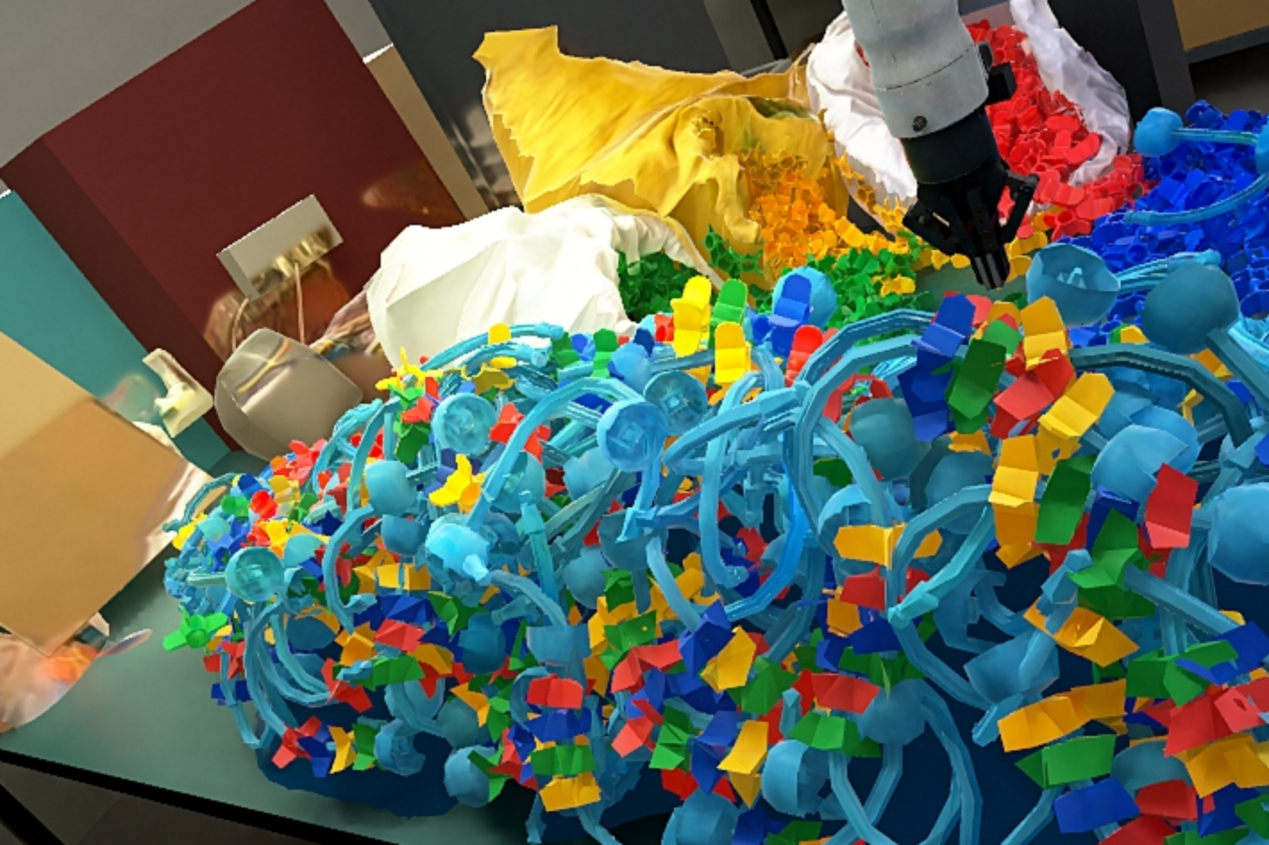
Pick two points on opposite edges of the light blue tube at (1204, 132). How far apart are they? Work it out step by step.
Physical size: about 11.4 cm
Edges: (1134, 132), (1254, 132)
Size in the image = 1254 - 1134 = 120 px
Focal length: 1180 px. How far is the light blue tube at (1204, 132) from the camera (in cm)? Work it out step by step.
Distance = focal length * physical size / size in the image = 1180 * 11.4 / 120 = 112.1 cm
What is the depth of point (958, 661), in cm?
66.5
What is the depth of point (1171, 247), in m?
1.122
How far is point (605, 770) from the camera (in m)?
0.820
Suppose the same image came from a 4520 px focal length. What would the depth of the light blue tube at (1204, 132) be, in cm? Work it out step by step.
Distance = focal length * physical size / size in the image = 4520 * 11.4 / 120 = 429.4 cm
